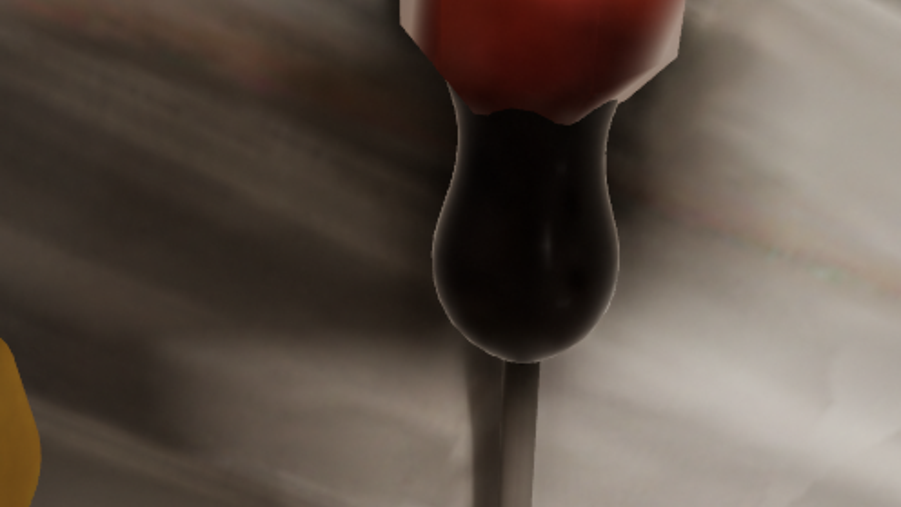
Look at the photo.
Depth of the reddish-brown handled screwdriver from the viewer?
around 16.1 centimeters
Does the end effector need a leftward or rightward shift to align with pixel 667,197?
right
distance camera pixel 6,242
around 20.2 centimeters
